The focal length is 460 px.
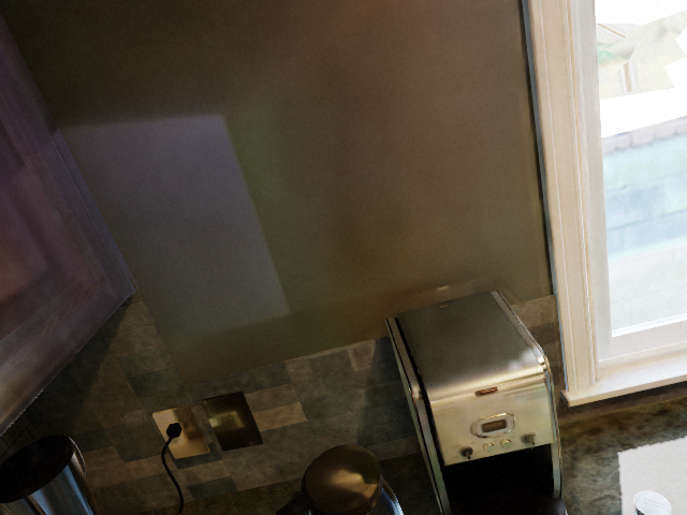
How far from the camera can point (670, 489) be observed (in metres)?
0.754

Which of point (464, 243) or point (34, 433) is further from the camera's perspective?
point (34, 433)

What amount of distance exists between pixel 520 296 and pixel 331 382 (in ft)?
1.271

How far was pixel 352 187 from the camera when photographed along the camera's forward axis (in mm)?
752

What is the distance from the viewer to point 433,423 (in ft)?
2.157

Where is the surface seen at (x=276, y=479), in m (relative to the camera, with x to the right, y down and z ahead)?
(-0.143, 0.474, 0.983)

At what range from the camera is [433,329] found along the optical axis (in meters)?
0.716

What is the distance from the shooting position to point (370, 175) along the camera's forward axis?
74.5cm

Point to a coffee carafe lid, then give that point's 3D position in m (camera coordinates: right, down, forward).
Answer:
(329,490), at (-0.022, 0.358, 0.705)

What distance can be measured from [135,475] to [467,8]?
3.525 feet

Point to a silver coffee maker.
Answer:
(492, 399)

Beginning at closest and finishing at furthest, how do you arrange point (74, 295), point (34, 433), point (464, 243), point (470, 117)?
1. point (74, 295)
2. point (470, 117)
3. point (464, 243)
4. point (34, 433)

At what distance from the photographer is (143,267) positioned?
80.4 centimetres

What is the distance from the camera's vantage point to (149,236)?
78.2 centimetres

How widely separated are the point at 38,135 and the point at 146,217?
0.618ft

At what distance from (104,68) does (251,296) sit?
42.4 centimetres

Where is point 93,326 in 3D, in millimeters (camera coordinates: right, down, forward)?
(-362, 100, 667)

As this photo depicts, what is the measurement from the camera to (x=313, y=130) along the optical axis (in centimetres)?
71.7

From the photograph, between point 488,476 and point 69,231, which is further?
point 488,476
